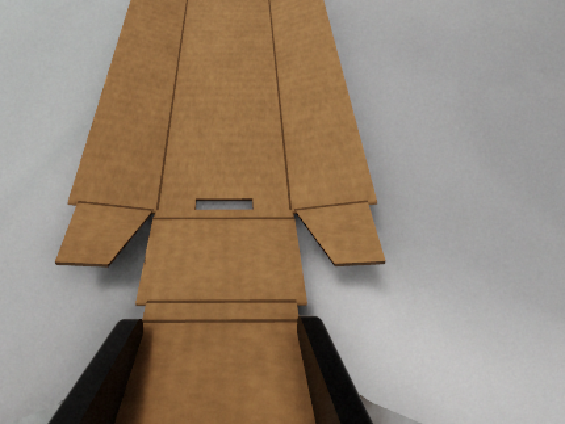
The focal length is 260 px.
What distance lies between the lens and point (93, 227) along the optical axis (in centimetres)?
7.8

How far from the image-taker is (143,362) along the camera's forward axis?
0.07 meters

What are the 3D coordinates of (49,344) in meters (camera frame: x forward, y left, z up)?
(0.076, 0.077, -0.042)

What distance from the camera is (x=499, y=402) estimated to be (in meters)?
0.10

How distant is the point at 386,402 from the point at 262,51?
15.7cm

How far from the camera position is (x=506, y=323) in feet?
0.36

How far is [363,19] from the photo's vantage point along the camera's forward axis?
0.16 meters

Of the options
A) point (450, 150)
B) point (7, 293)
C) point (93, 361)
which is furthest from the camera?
point (450, 150)

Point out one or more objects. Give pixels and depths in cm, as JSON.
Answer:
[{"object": "cardboard box", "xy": [229, 124], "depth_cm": 11.3}]

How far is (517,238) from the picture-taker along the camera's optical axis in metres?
0.12

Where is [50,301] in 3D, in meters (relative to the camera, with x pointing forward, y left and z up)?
(0.079, 0.082, -0.030)

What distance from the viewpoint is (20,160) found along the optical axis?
90 mm

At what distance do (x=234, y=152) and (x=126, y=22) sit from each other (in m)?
0.10

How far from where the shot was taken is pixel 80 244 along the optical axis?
0.07m

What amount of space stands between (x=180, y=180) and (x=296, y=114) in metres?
0.06

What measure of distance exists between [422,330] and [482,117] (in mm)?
111

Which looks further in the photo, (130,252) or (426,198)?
(426,198)
